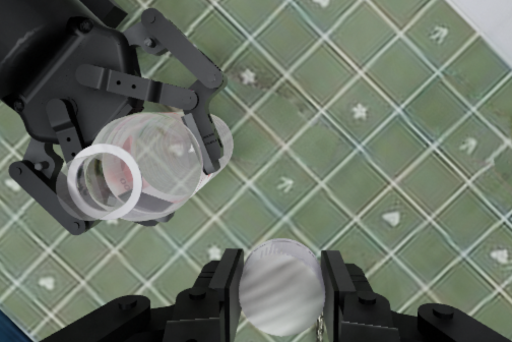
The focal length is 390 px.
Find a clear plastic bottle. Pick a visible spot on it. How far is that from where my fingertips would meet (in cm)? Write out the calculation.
Where the fingertips would meet: at (281, 280), depth ≈ 14.7 cm
Clear plastic bottle: at (125, 173), depth ≈ 16.0 cm
Ahead = object depth - fingertip depth = 16.0 - 14.7 = 1.3 cm
Right of the fingertips ≈ -6.4 cm
Down from the fingertips ≈ -4.0 cm
Total distance = √(ahead² + right² + down²) = √(1.3² + (-6.4)² + (-4.0)²) = 7.7 cm
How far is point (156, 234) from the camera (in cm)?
38.7
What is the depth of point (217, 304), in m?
0.105
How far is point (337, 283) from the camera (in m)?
0.119
